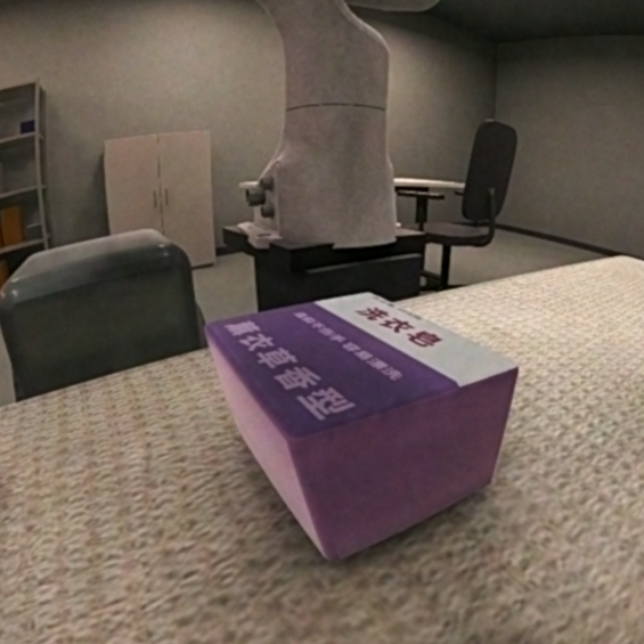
(1) Please identify which of the purple soap package located at (366, 384) and point (309, 283) is nearest the camera.
Solution: purple soap package located at (366, 384)
(2) Please identify which of point (284, 350) and point (324, 410) is nearest the camera.
Solution: point (324, 410)
(3) Please identify which of point (258, 424) and point (293, 222) is nearest the camera.
Solution: point (258, 424)
(4) Point (254, 358) — depth? [centimeters] Just the number.
Solution: 10.3
